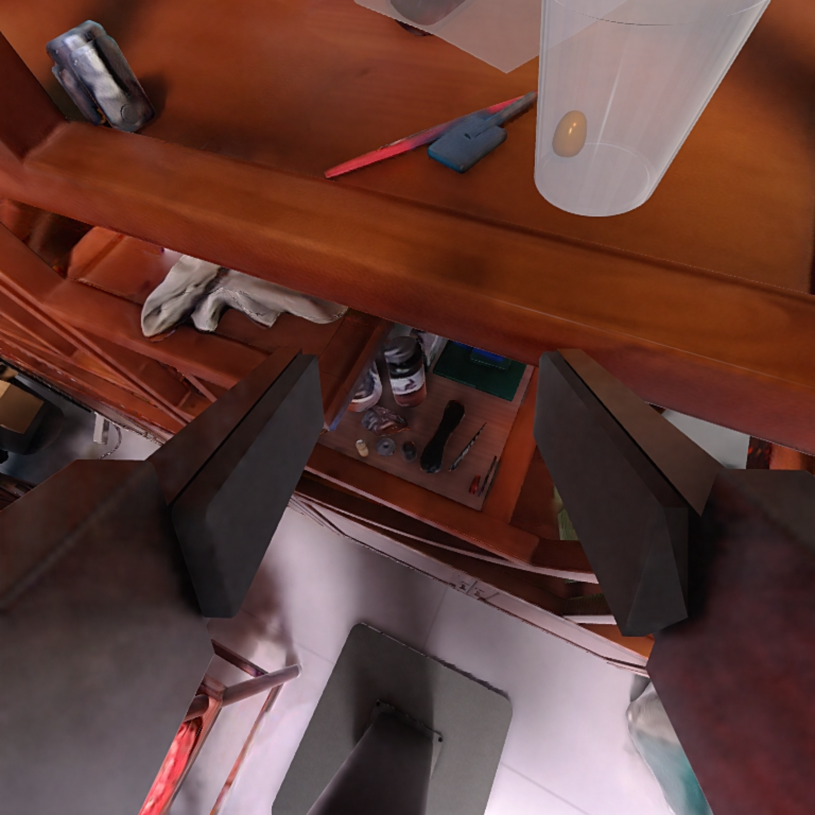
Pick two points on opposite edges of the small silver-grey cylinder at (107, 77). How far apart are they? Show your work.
True span ≈ 2.6 cm
Edge pixels: (71, 98), (129, 65)
Apparent span = sqrt((129 - 71)^2 + (98 - 65)^2) = 67 px
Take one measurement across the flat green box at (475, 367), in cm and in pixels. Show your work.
True span ≈ 10.5 cm
Edge pixels: (440, 354), (518, 383)
Apparent span = sqrt((518 - 440)^2 + (383 - 354)^2) = 83 px
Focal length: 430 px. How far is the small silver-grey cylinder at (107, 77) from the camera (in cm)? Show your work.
Depth = focal length * true span / apparent span = 430 * 2.6 / 67 = 16.7 cm
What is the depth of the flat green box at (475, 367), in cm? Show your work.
Depth = focal length * true span / apparent span = 430 * 10.5 / 83 = 54.4 cm
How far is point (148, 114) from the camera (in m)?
0.181
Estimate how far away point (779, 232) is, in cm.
13.0
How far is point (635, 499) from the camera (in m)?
0.040
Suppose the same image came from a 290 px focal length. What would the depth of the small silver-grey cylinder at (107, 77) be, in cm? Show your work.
Depth = focal length * true span / apparent span = 290 * 2.6 / 67 = 11.3 cm
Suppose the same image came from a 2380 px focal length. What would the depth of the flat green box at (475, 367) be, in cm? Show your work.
Depth = focal length * true span / apparent span = 2380 * 10.5 / 83 = 301.1 cm
